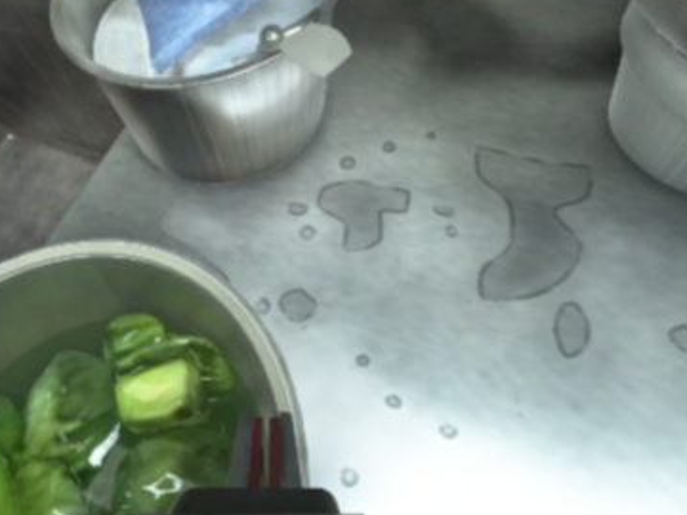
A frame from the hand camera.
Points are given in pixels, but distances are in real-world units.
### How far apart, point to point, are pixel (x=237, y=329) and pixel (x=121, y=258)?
5.5 cm.

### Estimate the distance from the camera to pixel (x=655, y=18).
25.6 cm.

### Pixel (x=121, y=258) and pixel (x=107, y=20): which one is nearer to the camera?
Pixel (x=121, y=258).

